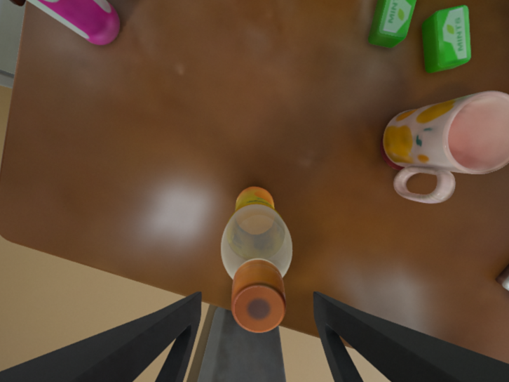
(1) how much do i slide the jaws over and up or down so they're lined up on the drink bottle at (240, 241)
Report lengths in inches. Roughly is fine. Don't use digits.
Solution: left: zero inches and up: one inch
(2) Relative to the hand, does point (410, 116) fall on the left or right?
Solution: right
(3) Checking alignment with the pink mug at (481, 120): does the arm go left or right?
Solution: right
(4) which closer to fingertip, point (258, 196) or point (103, 24)
Solution: point (258, 196)
(5) Is the gripper going to be short of the drink bottle at (240, 241) even after moving 0.5 inches in the direction it points? Reply YES or NO.
Solution: YES
(6) How far back from the lens is the pink mug at (481, 120)? Report lengths in inches. Roughly is fine. Don't use digits.
Solution: eight inches
(7) Ignoring left-right and up-down, how far ahead of the fingers along the approach axis is point (410, 116)? Report lengths in inches. Roughly is fine. Don't use digits.
Solution: five inches
